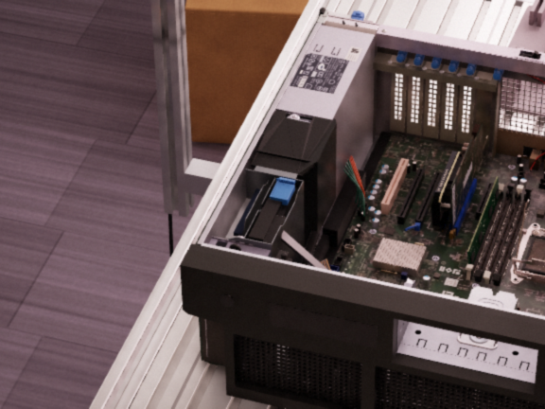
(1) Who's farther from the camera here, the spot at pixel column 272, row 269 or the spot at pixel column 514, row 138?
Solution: spot at pixel column 514, row 138
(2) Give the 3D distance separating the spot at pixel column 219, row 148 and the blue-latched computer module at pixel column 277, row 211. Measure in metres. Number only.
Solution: 1.60
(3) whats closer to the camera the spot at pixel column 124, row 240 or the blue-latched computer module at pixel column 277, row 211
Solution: blue-latched computer module at pixel column 277, row 211
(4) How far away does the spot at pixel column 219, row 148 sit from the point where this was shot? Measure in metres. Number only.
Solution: 3.69
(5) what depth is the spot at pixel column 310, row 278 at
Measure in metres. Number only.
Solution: 2.00
